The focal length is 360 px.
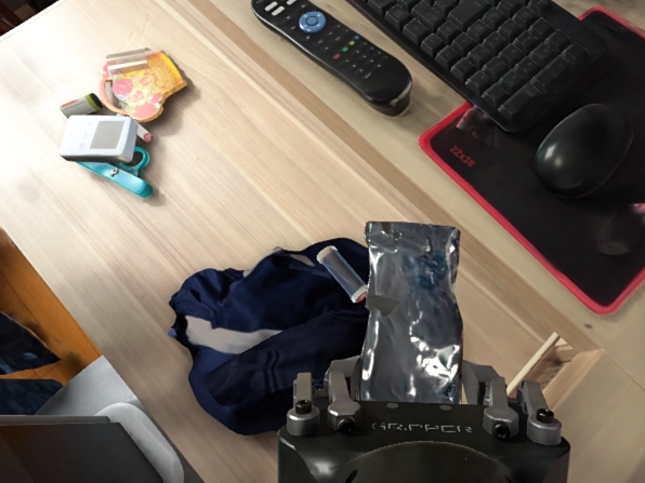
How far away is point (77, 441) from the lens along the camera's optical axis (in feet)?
2.004

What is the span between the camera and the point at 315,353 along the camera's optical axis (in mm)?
333

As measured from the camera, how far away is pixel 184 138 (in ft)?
1.550

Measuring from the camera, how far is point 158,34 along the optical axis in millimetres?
541

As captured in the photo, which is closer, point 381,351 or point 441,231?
point 381,351

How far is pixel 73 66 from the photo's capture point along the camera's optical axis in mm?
542

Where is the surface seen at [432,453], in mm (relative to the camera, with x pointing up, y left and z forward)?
(-49, -26, 75)

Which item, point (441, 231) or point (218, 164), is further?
point (218, 164)

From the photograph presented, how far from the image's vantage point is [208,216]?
1.404 ft

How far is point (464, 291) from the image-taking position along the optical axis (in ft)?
1.121

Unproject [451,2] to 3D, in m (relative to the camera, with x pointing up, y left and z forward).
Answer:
(0.215, -0.122, 0.338)

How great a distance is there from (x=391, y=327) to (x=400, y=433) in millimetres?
108

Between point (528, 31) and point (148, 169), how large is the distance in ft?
1.364

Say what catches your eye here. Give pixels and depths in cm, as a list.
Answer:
- black keyboard [473, 28]: 32.3 cm
- blue cylinder [329, 260]: 33.9 cm
- shiny dark pouch [417, 356]: 20.1 cm
- remote control [364, 75]: 32.7 cm
- black computer mouse [569, 174]: 25.3 cm

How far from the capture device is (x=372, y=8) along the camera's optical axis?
1.182 feet

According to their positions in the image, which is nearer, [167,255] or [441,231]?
[441,231]

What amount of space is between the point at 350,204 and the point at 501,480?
34.4 cm

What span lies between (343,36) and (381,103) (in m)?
0.080
